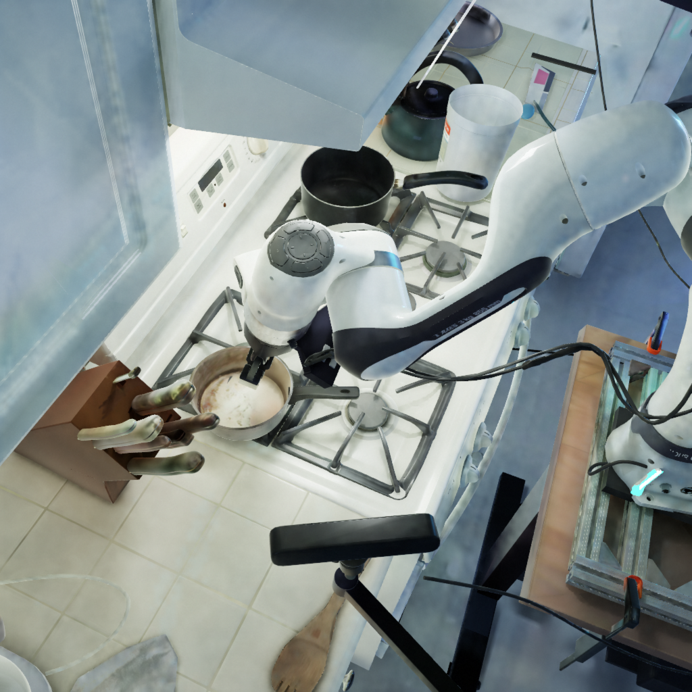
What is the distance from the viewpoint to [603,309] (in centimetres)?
259.1

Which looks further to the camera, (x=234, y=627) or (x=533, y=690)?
(x=533, y=690)

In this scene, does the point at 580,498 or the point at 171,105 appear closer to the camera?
the point at 171,105

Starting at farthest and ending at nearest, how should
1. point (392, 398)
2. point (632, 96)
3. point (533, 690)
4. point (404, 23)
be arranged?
point (632, 96), point (533, 690), point (392, 398), point (404, 23)

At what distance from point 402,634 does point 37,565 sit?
1.746ft

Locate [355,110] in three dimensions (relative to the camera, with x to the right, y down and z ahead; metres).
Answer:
(0.008, -0.199, 0.599)

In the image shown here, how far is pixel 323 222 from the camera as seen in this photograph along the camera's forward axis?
1.367 meters

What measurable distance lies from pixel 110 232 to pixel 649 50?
70.07 inches

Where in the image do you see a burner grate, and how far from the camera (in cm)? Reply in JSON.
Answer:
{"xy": [422, 453], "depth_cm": 113.6}

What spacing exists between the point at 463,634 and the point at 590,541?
729 millimetres

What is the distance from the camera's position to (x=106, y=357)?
103.8cm

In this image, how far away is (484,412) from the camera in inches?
50.92

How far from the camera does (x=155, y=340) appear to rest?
4.025 ft

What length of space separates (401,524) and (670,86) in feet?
5.601

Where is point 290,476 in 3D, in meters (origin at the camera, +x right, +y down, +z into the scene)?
(-0.086, 0.202, 1.102)

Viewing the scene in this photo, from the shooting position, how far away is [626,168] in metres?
0.671

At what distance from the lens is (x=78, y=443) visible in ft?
2.992

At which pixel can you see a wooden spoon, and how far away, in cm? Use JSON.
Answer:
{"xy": [310, 653], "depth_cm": 94.5}

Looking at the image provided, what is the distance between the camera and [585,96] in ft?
5.863
